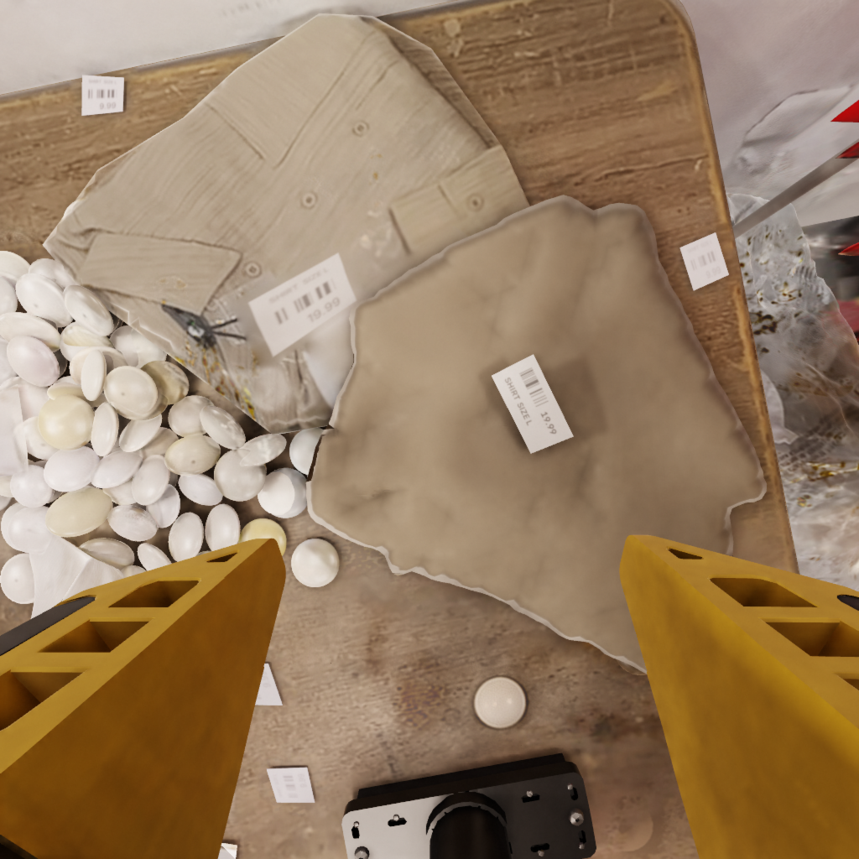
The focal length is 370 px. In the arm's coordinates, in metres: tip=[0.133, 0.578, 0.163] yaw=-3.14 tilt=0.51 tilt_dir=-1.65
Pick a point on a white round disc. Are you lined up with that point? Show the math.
White round disc: pixel (240, 488)
Going straight down, the gripper lands at: (439, 469)
Offset right in the picture: about -0.160 m
Offset up in the picture: about -0.012 m
Picture right, in the arm's axes = (cos(yaw), sin(yaw)) = (cos(-3.14), sin(-3.14)) = (-1.000, -0.002)
Picture up, in the arm's axes = (-sin(yaw), cos(yaw)) = (0.002, -1.000)
Move = offset right * picture right + offset up * picture up = -0.160 * (-1.000, -0.002) + (-0.012) * (0.002, -1.000) = (0.160, 0.012) m
Goal = tip + move = (0.133, 0.578) + (0.160, 0.012) = (0.293, 0.590) m
Length of the move = sqrt(0.160^2 + 0.012^2) = 0.160 m
Lined up (within 0.02 m)? 0.160 >= 0.02, so no
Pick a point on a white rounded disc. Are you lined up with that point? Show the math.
White rounded disc: pixel (300, 492)
Going straight down, the gripper lands at: (439, 469)
Offset right in the picture: about -0.120 m
Offset up in the picture: about -0.020 m
Picture right, in the arm's axes = (cos(yaw), sin(yaw)) = (cos(-3.14), sin(-3.14)) = (-1.000, -0.002)
Picture up, in the arm's axes = (-sin(yaw), cos(yaw)) = (0.002, -1.000)
Move = offset right * picture right + offset up * picture up = -0.120 * (-1.000, -0.002) + (-0.020) * (0.002, -1.000) = (0.120, 0.020) m
Goal = tip + move = (0.133, 0.578) + (0.120, 0.020) = (0.253, 0.598) m
Length of the move = sqrt(0.120^2 + 0.020^2) = 0.122 m
Lined up (within 0.02 m)? 0.122 >= 0.02, so no
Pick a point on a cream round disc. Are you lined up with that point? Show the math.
Cream round disc: pixel (85, 514)
Going straight down, the gripper lands at: (439, 469)
Offset right in the picture: about -0.284 m
Offset up in the picture: about -0.031 m
Picture right, in the arm's axes = (cos(yaw), sin(yaw)) = (cos(-3.14), sin(-3.14)) = (-1.000, -0.002)
Picture up, in the arm's axes = (-sin(yaw), cos(yaw)) = (0.002, -1.000)
Move = offset right * picture right + offset up * picture up = -0.284 * (-1.000, -0.002) + (-0.031) * (0.002, -1.000) = (0.284, 0.032) m
Goal = tip + move = (0.133, 0.578) + (0.284, 0.032) = (0.417, 0.610) m
Length of the move = sqrt(0.284^2 + 0.032^2) = 0.286 m
Lined up (within 0.02 m)? 0.286 >= 0.02, so no
